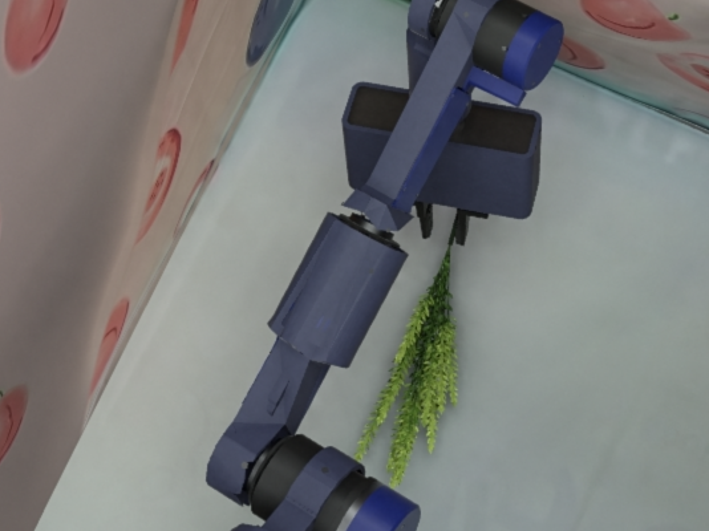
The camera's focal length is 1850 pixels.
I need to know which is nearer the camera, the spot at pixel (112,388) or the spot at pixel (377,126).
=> spot at pixel (377,126)
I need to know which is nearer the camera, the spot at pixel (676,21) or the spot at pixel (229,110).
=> spot at pixel (676,21)
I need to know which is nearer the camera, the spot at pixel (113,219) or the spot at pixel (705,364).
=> spot at pixel (113,219)
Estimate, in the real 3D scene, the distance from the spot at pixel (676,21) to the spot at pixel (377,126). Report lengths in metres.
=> 0.24
